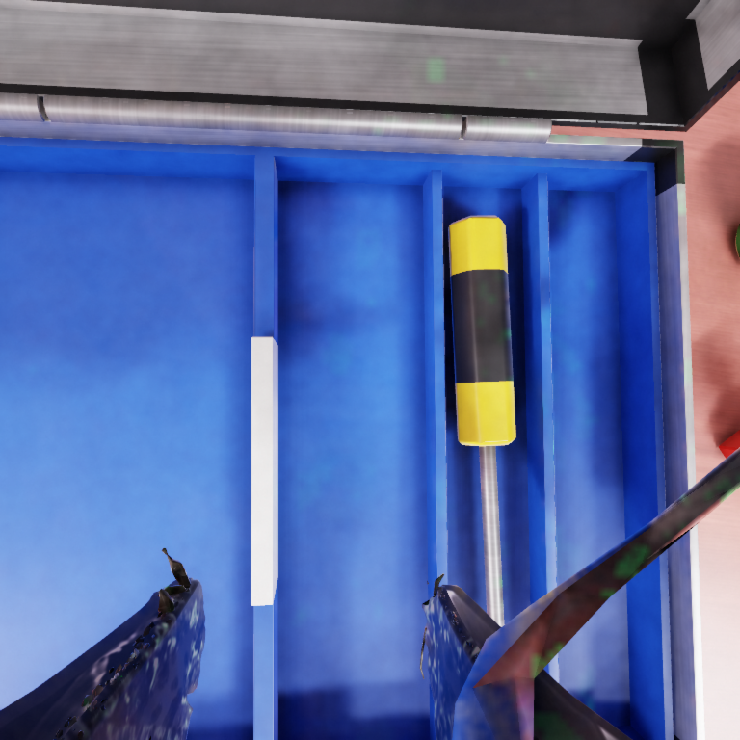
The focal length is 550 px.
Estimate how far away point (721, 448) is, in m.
0.300
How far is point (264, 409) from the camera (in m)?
0.132
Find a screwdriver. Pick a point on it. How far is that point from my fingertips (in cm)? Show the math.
Where the fingertips would meet: pixel (322, 610), depth: about 9.2 cm
Screwdriver: pixel (469, 237), depth: about 14.6 cm
Forward = object depth - fingertip depth = 14.6 - 9.2 = 5.4 cm
Right of the fingertips: about 3.5 cm
Down from the fingertips: about -7.6 cm
Total distance = sqrt(forward^2 + right^2 + down^2) = sqrt(5.4^2 + 3.5^2 + (-7.6)^2) = 10.0 cm
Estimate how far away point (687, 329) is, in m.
0.142
